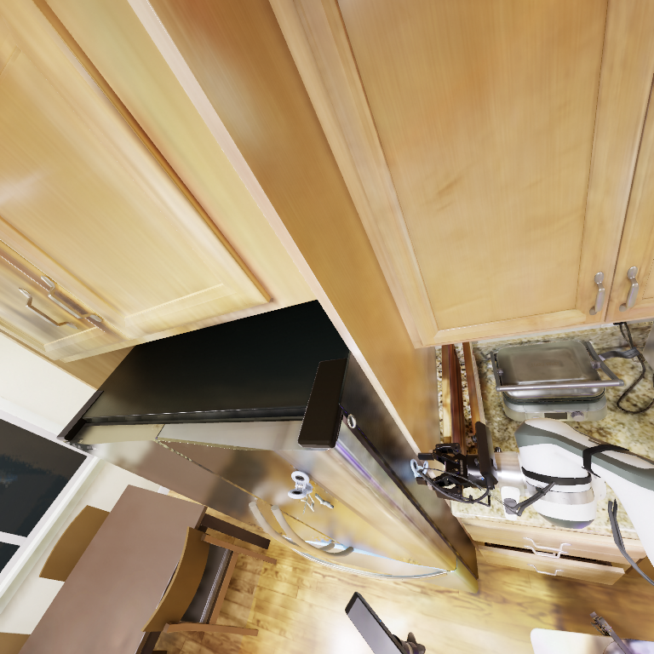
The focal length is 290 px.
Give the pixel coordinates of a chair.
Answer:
(201, 567)

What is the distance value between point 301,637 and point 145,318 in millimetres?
2084

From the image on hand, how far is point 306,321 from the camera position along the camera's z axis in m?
0.647

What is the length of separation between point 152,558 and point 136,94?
2116mm

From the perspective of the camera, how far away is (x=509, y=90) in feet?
1.445

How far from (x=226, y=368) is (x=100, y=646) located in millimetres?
1810

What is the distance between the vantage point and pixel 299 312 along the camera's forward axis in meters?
0.690

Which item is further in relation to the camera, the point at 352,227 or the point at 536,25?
the point at 352,227

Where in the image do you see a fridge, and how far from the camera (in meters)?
(366,495), 0.549 meters

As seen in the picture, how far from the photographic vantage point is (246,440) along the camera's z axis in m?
0.509

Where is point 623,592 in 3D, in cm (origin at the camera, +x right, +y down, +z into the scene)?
(129.6, 115.8, 124.7)

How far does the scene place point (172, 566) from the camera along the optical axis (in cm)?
148.1

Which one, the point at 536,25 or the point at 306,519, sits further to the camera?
the point at 306,519

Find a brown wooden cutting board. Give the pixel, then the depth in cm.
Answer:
(477,400), 87.8 cm

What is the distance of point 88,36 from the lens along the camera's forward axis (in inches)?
11.04

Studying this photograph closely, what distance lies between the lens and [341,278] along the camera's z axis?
49.8 cm

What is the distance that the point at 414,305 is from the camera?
0.772 meters

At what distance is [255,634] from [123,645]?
0.747 meters

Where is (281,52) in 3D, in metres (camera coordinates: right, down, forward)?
(-0.071, -0.428, 0.445)

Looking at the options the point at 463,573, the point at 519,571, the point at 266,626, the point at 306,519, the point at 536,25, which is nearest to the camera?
the point at 536,25
